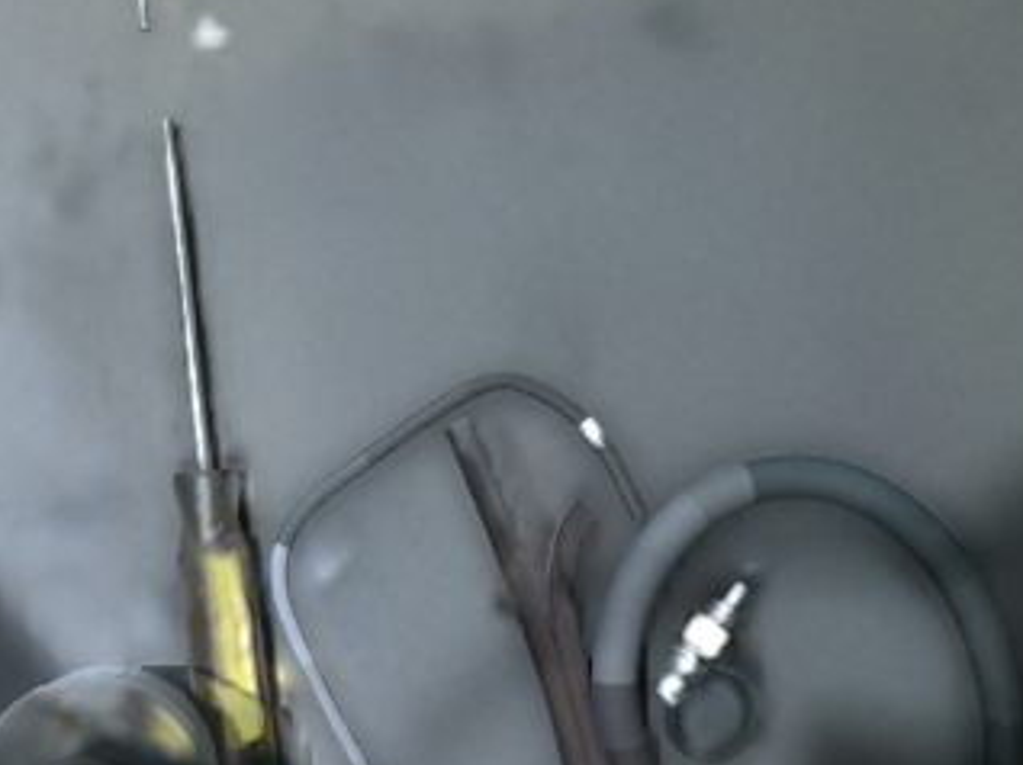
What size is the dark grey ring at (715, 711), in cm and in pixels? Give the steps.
True size ≈ 2.7 cm
Opposite edges: (679, 751), (745, 685)
Size in the image = sqrt((745 - 679)^2 + (751 - 685)^2) = 93 px
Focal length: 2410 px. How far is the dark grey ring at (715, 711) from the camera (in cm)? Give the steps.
Distance from the camera = focal length * true size / size in the image = 2410 * 2.7 / 93 = 70.0 cm
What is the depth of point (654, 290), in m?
0.696
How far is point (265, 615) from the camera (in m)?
0.691
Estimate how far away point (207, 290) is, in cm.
69.2
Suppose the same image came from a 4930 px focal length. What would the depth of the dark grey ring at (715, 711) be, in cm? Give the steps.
Distance from the camera = focal length * true size / size in the image = 4930 * 2.7 / 93 = 143.1 cm
